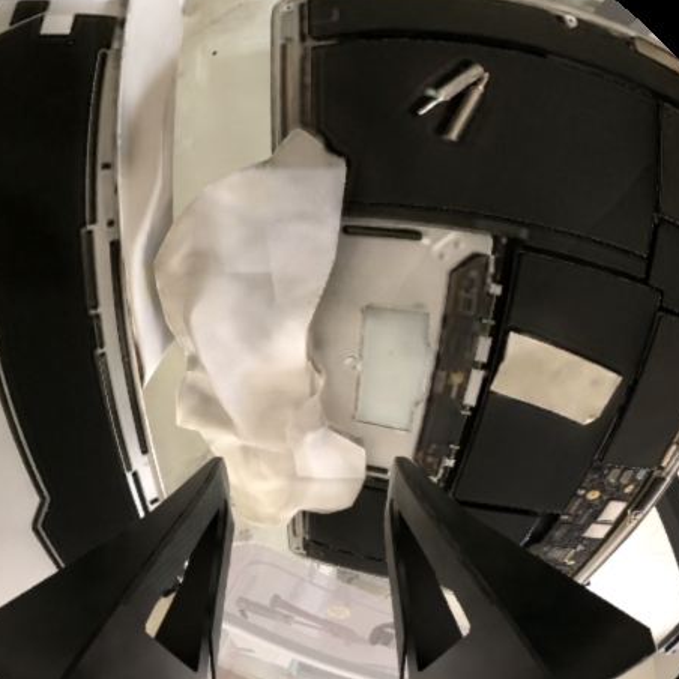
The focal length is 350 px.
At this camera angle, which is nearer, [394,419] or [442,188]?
[442,188]

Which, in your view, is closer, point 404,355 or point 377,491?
point 404,355

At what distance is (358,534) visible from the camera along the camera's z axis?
17.5cm

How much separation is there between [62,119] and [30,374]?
0.091 m

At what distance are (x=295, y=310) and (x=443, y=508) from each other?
0.269ft

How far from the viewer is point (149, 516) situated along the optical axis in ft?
0.180

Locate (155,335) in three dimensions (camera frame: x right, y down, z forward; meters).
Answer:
(-0.076, -0.004, 0.131)

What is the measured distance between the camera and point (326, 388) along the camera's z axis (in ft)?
0.480

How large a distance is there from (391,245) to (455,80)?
0.205 ft

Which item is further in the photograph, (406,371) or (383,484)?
(383,484)

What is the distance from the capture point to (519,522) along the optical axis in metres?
0.145

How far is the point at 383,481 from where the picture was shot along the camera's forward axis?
15.8 centimetres

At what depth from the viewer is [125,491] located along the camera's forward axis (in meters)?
0.123

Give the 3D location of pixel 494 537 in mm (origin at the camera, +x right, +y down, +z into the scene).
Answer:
(30, 35, 53)

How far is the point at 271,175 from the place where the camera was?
112 mm

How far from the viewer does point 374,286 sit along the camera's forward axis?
12.5 centimetres

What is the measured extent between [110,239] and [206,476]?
0.091 m
